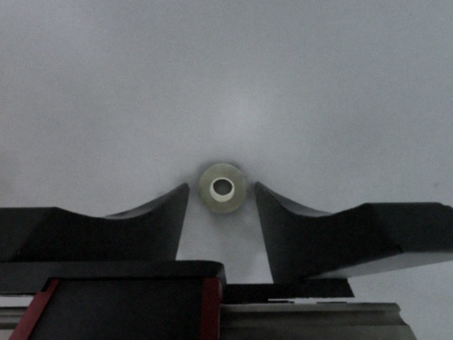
the spot at pixel [92, 139] left-right relation to gripper ... left
the spot at pixel [95, 76] distance from fingertips ... 161 millimetres
L/R of the spot at pixel [143, 26] w.r.t. gripper ... left
gripper advance to level with the spot at pixel [143, 26] ... 115 millimetres
